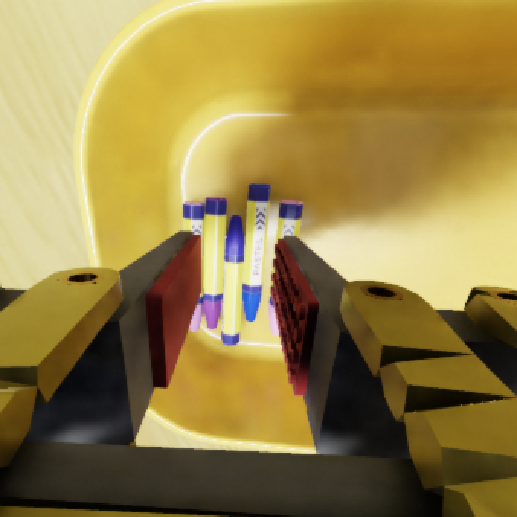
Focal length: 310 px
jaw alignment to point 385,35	Right 4.4 centimetres, up 6.9 centimetres
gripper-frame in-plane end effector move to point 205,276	Left 1.9 centimetres, down 2.2 centimetres
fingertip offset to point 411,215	Right 8.5 centimetres, up 1.1 centimetres, forward 5.3 centimetres
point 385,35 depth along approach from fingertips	1.2 centimetres
